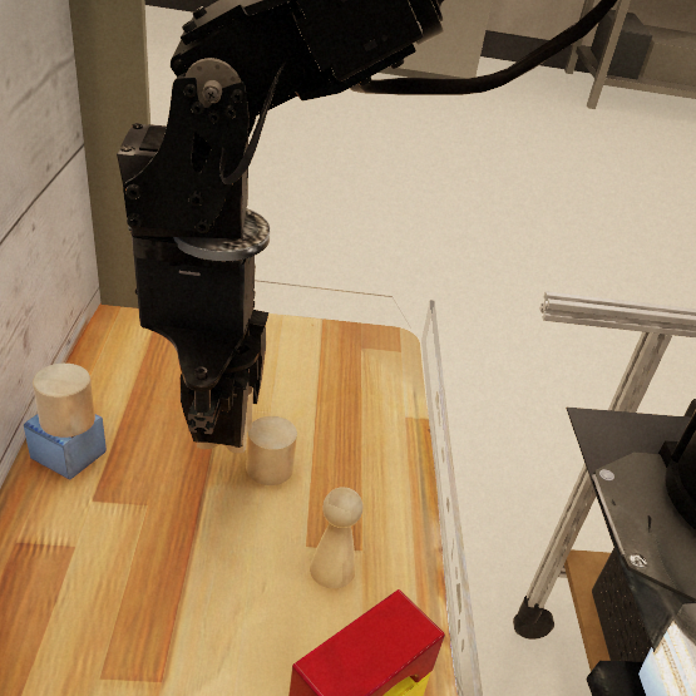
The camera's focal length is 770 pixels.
Give me the depth of the blue cube located at (48, 450).
1) 43.4 centimetres 2) 62.7 centimetres
Answer:
1
Judge whether the red arch located at (376, 655) lies more than 57 centimetres away from the camera.
1) Yes 2) No
Answer:
2
Need depth of the cylinder located at (62, 381) from the camera.
1) 41.9 centimetres 2) 62.2 centimetres
Answer:
1
Looking at this photo, would you say pixel (274, 671) is nearer to the camera than pixel (433, 477)?
1) Yes 2) No
Answer:
1
Please compute the straight-line distance between the red arch located at (376, 655) and the blue cube located at (48, 450).
1) 58.6 centimetres 2) 36.7 centimetres 3) 23.0 centimetres 4) 93.7 centimetres
Answer:
3
